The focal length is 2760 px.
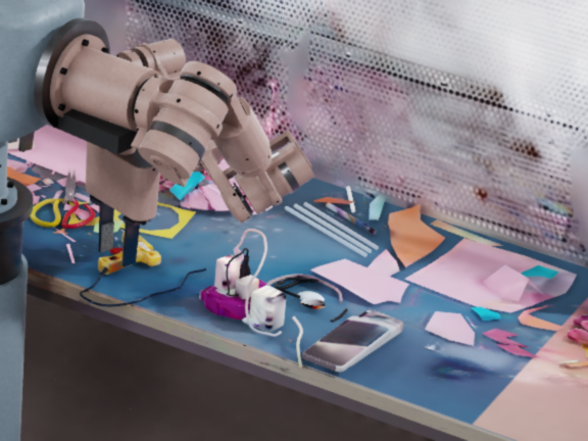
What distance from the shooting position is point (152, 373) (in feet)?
18.609

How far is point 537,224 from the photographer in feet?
15.309

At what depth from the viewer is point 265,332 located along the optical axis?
4304 mm

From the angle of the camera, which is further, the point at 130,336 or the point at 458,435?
the point at 130,336

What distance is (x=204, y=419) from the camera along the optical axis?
18.131 ft

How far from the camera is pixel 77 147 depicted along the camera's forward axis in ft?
16.037

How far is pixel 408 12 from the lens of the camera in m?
4.654

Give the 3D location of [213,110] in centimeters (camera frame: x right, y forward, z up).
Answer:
(-11.4, 392.4, 15.6)

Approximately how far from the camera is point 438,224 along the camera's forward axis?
474.3 cm

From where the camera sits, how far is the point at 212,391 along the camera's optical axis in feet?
18.459

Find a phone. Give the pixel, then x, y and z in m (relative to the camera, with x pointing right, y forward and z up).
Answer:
(346, 343), at (0.082, 4.282, -0.191)

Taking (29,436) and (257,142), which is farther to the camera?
(29,436)

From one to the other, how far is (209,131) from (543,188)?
2.931ft

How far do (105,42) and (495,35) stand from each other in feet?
2.613

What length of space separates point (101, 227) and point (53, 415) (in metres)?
1.088

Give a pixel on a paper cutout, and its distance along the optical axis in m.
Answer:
[186, 218], 4.676 m

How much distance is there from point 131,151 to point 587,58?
769mm

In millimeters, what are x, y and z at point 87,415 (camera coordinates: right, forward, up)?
(-412, 5498, -390)

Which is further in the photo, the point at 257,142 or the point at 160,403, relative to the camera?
the point at 160,403
